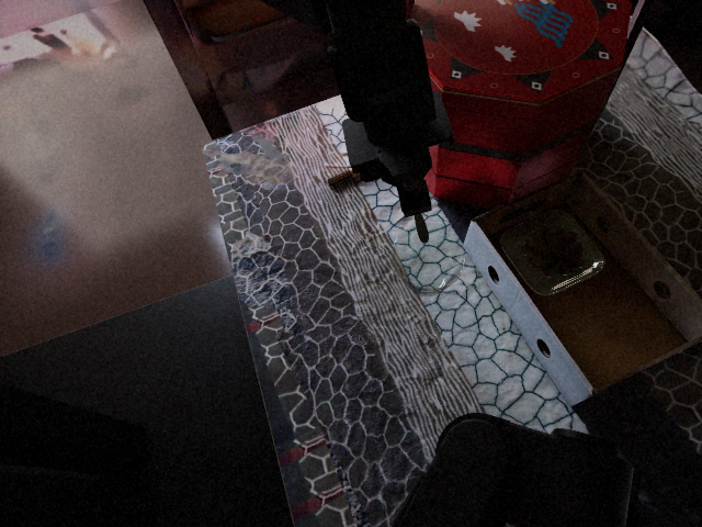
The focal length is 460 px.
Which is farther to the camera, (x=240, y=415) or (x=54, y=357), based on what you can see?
(x=54, y=357)

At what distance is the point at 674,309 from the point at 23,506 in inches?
30.33

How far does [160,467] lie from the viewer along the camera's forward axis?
2.471 feet

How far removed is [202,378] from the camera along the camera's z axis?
0.816 meters

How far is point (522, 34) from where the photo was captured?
550 millimetres

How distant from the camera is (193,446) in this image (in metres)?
0.763

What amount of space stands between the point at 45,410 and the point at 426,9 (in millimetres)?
690

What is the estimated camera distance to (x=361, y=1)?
365mm

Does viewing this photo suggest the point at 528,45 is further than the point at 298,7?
Yes

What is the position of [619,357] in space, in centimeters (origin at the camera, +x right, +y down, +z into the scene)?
(32.9, 11.5, 56.8)

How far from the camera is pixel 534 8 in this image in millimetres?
570

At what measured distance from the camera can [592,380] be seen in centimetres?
55.8

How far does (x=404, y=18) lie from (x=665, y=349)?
499 millimetres

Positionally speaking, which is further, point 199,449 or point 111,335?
point 111,335

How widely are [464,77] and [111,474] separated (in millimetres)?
798

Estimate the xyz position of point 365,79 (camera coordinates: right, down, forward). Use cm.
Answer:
(1.2, -14.7, 36.9)

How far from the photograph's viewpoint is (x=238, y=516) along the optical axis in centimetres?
70.6
